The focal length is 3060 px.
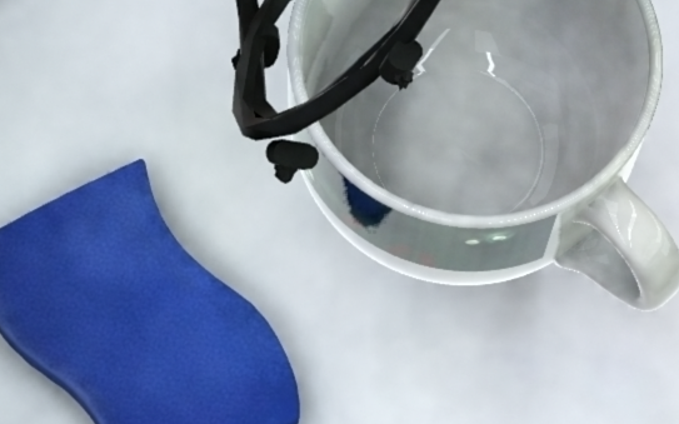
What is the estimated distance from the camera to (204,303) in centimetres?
105.4

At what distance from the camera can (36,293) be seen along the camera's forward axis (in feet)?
3.480

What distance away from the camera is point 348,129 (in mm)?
1046

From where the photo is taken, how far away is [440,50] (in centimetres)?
105.9

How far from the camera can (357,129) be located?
1.048 metres

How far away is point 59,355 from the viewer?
1.055 m

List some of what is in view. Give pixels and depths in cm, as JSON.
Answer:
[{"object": "blue sponge", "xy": [96, 299], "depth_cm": 105.9}]

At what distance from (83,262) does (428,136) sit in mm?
128

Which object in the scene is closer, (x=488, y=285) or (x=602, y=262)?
(x=602, y=262)

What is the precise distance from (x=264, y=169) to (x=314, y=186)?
0.339 ft

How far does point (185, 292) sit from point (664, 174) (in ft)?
0.601

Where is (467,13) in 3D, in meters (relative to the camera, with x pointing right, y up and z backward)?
(0.044, 0.069, -1.057)

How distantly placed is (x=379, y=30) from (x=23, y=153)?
0.142 metres

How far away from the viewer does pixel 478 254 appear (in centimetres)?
97.7

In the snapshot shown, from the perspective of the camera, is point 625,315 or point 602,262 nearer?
point 602,262

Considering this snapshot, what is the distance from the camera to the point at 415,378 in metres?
1.072

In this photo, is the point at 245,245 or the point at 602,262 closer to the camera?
the point at 602,262

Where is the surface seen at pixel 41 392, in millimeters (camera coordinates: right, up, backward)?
(-103, -63, -1063)
